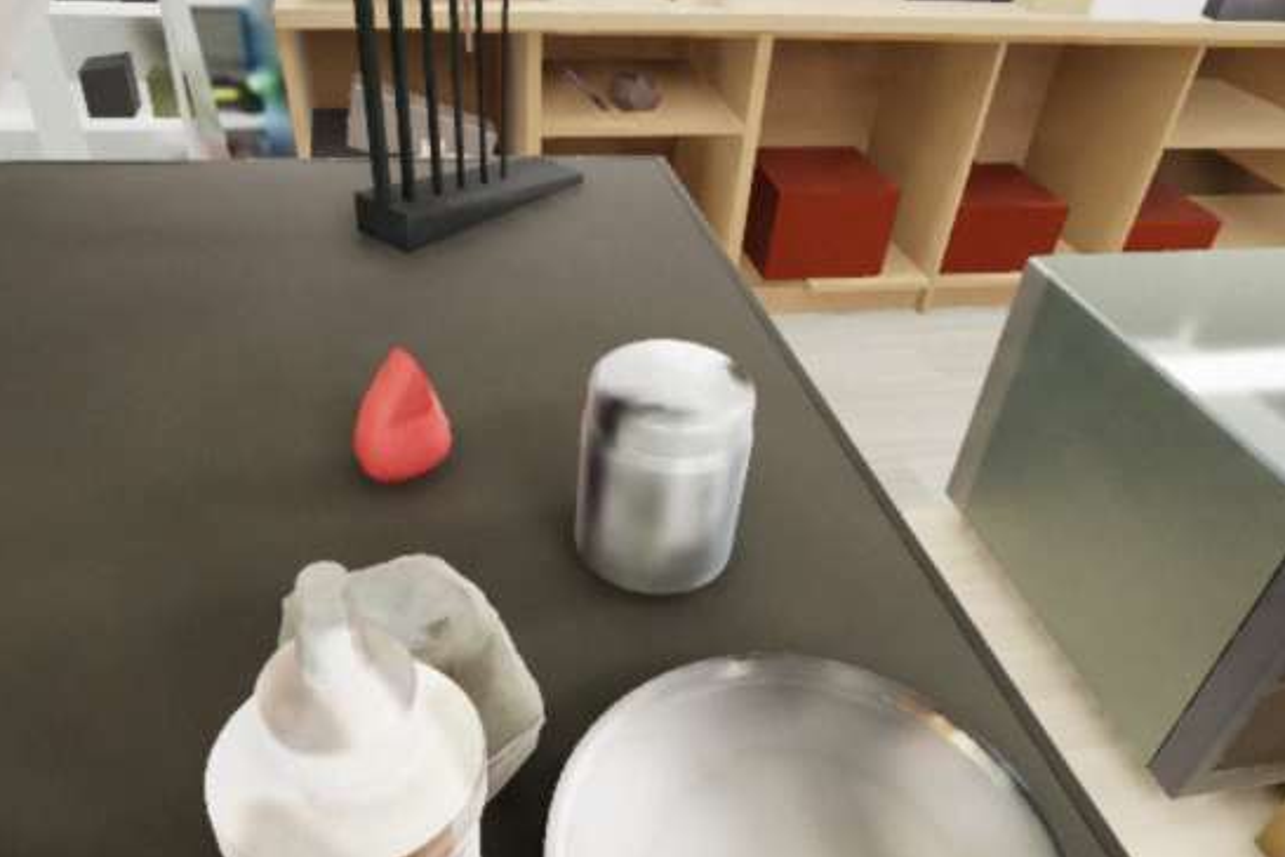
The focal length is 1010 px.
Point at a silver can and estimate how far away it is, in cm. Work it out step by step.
Pixel: (693, 469)
Endpoints: (656, 593), (673, 341)
Apparent size = √((673 − 656)² + (593 − 341)²) = 253 px
Real size ≈ 9.1 cm
Distance from the camera = focal length × real size ÷ apparent size = 1010 × 9.1 ÷ 253 = 36.3 cm
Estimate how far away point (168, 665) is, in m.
0.33
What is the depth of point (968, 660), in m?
0.36
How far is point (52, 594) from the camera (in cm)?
35.0
